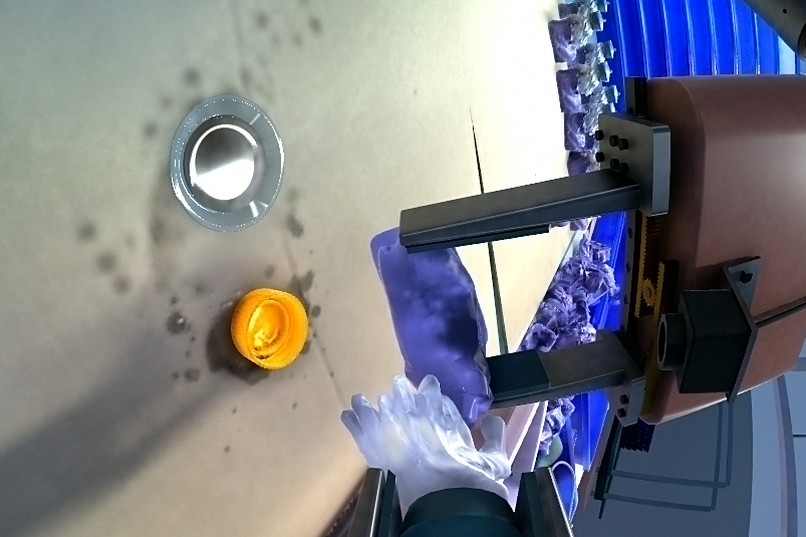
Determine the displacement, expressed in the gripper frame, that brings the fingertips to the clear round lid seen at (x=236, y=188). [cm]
left: 8.6 centimetres / up: 5.7 centimetres / forward: 8.3 centimetres
